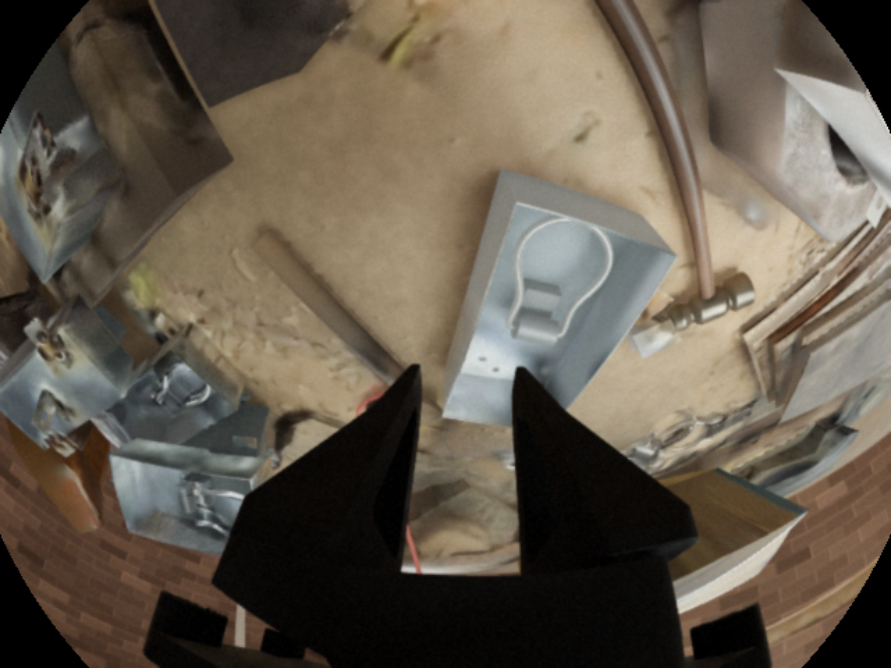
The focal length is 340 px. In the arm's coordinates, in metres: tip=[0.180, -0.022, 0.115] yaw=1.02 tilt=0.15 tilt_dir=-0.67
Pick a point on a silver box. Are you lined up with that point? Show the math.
Silver box: at (585, 255)
Spot straight below the gripper: (471, 221)
Gap right in the picture ≈ 0.079 m
Gap up in the picture ≈ -0.020 m
Picture right, in the arm's axes = (cos(yaw), sin(yaw)) = (cos(1.02), sin(1.02)) = (0.523, 0.852)
Picture up, in the arm's axes = (-sin(yaw), cos(yaw)) = (-0.852, 0.523)
Move = gap right * picture right + gap up * picture up = 0.079 * (0.523, 0.852) + (-0.020) * (-0.852, 0.523) = (0.058, 0.057) m
Goal = tip + move = (0.180, -0.022) + (0.058, 0.057) = (0.238, 0.035) m
Length of the move = sqrt(0.058^2 + 0.057^2) = 0.081 m
Lined up (within 0.02 m)? 0.081 >= 0.02, so no
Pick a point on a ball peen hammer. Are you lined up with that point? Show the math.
Ball peen hammer: at (646, 60)
Spot straight below the gripper: (471, 221)
Gap right in the picture ≈ 0.089 m
Gap up in the picture ≈ 0.113 m
Picture right, in the arm's axes = (cos(yaw), sin(yaw)) = (cos(1.02), sin(1.02)) = (0.523, 0.852)
Picture up, in the arm's axes = (-sin(yaw), cos(yaw)) = (-0.852, 0.523)
Move = gap right * picture right + gap up * picture up = 0.089 * (0.523, 0.852) + 0.113 * (-0.852, 0.523) = (-0.050, 0.135) m
Goal = tip + move = (0.180, -0.022) + (-0.050, 0.135) = (0.130, 0.113) m
Length of the move = sqrt((-0.050)^2 + 0.135^2) = 0.144 m
Lined up (within 0.02 m)? 0.144 >= 0.02, so no
